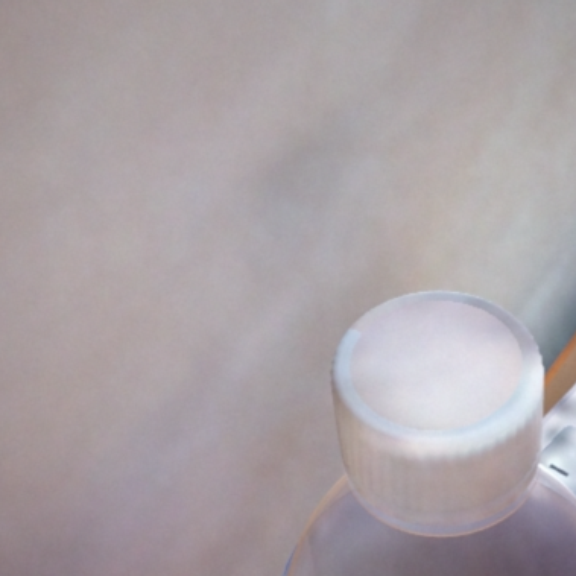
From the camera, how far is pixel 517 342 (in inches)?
9.21

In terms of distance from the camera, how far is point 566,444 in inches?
18.27

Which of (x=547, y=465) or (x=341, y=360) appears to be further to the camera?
(x=547, y=465)

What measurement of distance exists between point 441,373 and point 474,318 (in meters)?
0.013

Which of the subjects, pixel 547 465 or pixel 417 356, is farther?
pixel 547 465

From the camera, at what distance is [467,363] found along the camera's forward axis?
0.232 meters

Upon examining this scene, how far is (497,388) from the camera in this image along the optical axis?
0.228m

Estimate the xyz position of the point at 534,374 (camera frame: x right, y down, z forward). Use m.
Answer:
(0.038, 0.013, 0.229)

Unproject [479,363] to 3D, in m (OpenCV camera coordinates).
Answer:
(0.030, 0.012, 0.232)

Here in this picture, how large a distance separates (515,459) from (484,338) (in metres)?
0.019

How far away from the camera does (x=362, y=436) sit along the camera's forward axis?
22.8cm

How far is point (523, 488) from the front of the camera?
238 mm

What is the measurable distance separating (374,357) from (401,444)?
1.7 cm

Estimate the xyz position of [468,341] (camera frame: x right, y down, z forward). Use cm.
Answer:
(2.8, 0.8, 23.5)

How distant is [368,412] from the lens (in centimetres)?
22.8

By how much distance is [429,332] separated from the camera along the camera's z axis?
23.8 cm

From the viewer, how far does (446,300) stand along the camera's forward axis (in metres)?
0.242
